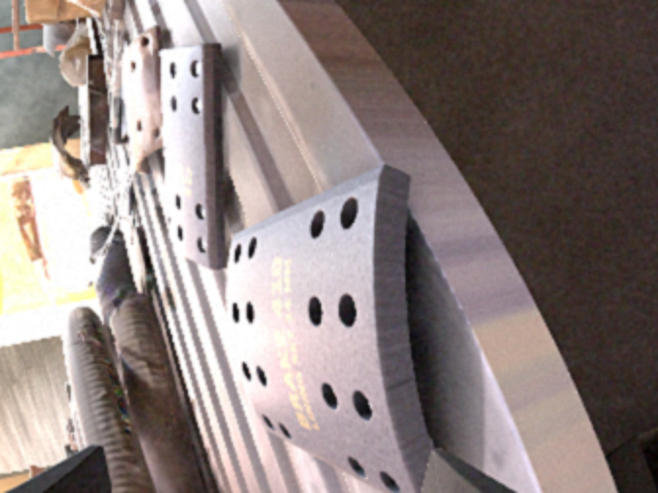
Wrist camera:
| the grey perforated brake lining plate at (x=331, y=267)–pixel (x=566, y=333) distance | 76.5 cm |
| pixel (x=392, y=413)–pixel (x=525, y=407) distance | 5.4 cm |
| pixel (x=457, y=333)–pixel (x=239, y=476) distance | 42.9 cm |
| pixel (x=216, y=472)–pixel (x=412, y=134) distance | 54.7 cm |
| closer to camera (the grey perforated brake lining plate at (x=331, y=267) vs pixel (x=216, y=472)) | the grey perforated brake lining plate at (x=331, y=267) |
